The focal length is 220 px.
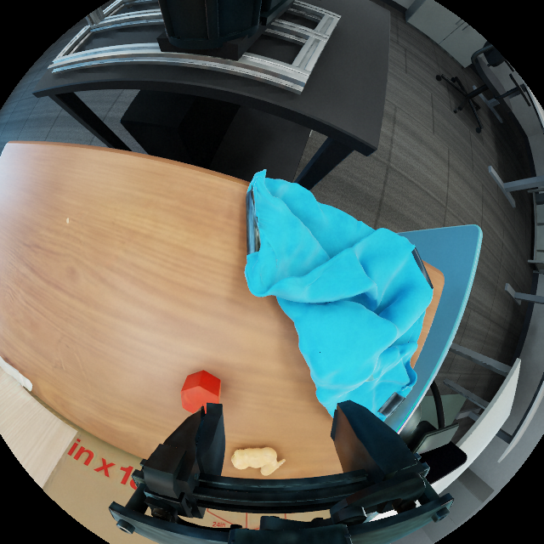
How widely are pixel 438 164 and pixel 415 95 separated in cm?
55.9

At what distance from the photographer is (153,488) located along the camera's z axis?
34 mm

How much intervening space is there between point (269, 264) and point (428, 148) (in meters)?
1.492

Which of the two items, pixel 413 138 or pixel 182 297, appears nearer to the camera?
pixel 182 297

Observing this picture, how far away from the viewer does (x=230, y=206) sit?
0.541ft

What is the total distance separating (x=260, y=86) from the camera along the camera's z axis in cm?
15.6

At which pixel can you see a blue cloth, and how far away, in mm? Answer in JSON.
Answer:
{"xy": [320, 274], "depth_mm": 143}

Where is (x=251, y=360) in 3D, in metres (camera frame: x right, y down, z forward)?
(-0.018, 0.076, 0.176)

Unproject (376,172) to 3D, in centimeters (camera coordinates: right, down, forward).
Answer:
(51.3, -48.8, 91.4)

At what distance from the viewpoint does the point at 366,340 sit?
135mm

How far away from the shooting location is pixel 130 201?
5.98 inches

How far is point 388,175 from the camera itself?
3.034 ft

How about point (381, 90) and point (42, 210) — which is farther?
point (381, 90)

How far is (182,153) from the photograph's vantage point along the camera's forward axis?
0.465 meters

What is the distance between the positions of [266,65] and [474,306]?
184.6 centimetres

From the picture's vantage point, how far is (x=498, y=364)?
550mm

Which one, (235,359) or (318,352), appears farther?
(235,359)

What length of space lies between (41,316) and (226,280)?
227 mm
